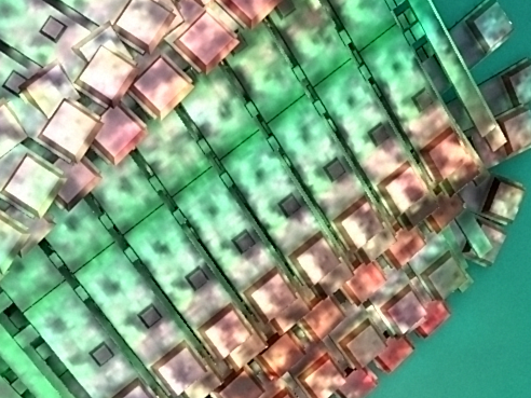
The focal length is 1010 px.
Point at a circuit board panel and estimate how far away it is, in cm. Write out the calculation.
Location: (193, 38)
Edge pixels: (177, 53), (215, 14)
Span in the image = sqrt((215 - 177)^2 + (53 - 14)^2) = 54 px
Actual span ≈ 1.0 cm
Depth = focal length * actual span / span in the image = 1010 * 1.0 / 54 = 18.7 cm
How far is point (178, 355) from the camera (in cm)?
20.0
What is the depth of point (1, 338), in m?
0.189
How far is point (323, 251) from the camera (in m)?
0.206
